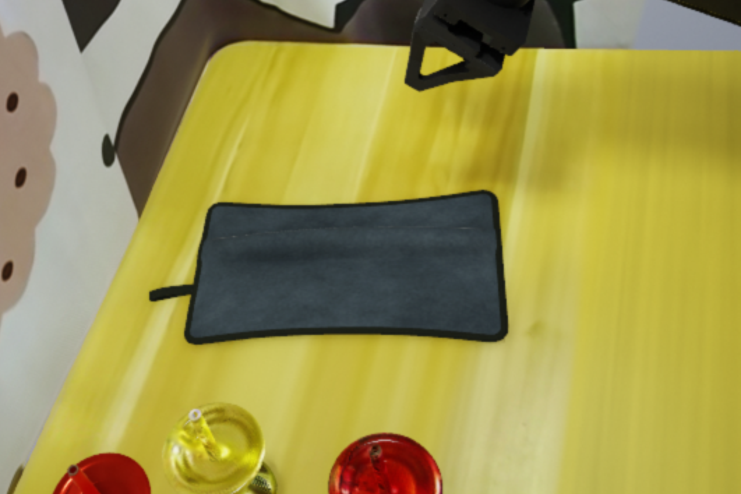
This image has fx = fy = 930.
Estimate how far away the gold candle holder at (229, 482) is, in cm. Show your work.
Physical size: about 6.6 cm
Edges: (170, 485), (263, 460)
Apparent size = sqrt((263 - 170)^2 + (485 - 460)^2) = 96 px
Distance from the camera = focal length * physical size / apparent size = 930 * 6.6 / 96 = 63.9 cm
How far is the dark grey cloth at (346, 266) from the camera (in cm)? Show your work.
Physical size: about 26.9 cm
Edges: (195, 268), (503, 265)
Apparent size = sqrt((503 - 195)^2 + (268 - 265)^2) = 308 px
Distance from the camera = focal length * physical size / apparent size = 930 * 26.9 / 308 = 81.2 cm
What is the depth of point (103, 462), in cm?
65.5
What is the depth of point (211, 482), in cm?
63.7
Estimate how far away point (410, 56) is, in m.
0.669
